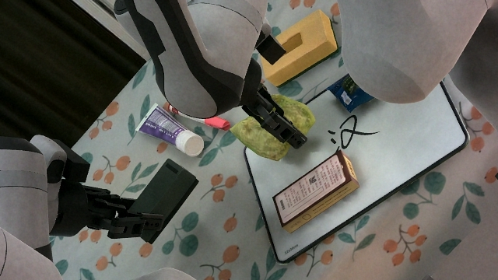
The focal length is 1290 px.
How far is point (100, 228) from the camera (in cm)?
167.2
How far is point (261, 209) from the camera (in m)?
1.756
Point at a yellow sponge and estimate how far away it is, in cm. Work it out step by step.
Location: (299, 48)
Opposite edges: (263, 70), (332, 27)
Size in the image = sqrt((332 - 263)**2 + (70 - 27)**2) = 81 px
Real size ~ 11.7 cm
Depth = focal length * real size / size in the image = 1290 * 11.7 / 81 = 186.3 cm
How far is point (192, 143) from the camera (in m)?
1.883
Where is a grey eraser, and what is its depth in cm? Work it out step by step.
Location: (166, 195)
Opposite edges: (144, 189), (175, 213)
Size in the image = sqrt((175 - 144)**2 + (213 - 189)**2) = 39 px
Real size ~ 5.7 cm
Depth = focal length * real size / size in the image = 1290 * 5.7 / 39 = 188.5 cm
